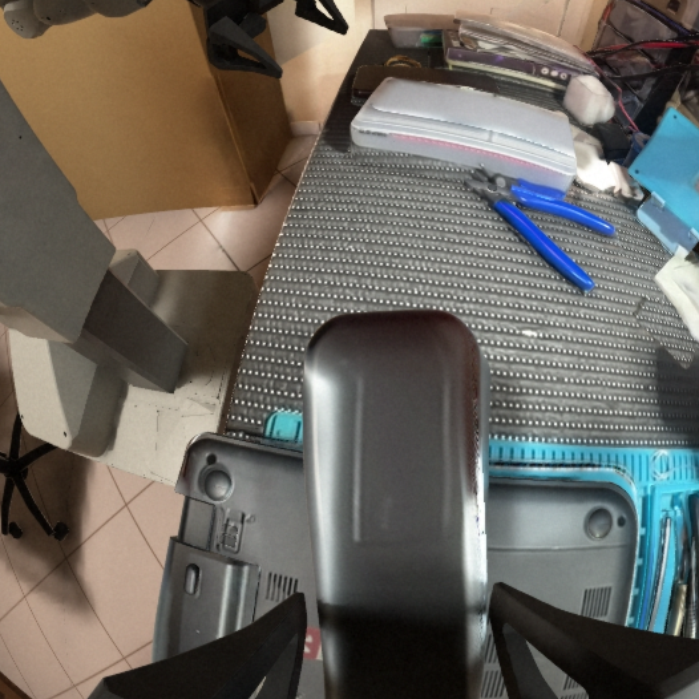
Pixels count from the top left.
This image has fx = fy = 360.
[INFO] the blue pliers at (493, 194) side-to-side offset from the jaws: 3.3 inches to the right
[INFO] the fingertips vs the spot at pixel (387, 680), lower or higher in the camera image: higher
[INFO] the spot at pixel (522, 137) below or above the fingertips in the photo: above
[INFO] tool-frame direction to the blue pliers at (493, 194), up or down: up
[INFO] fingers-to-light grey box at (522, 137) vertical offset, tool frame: 9.7 inches up
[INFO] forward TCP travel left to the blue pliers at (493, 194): 6.5 inches
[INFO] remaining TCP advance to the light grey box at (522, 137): 6.1 inches
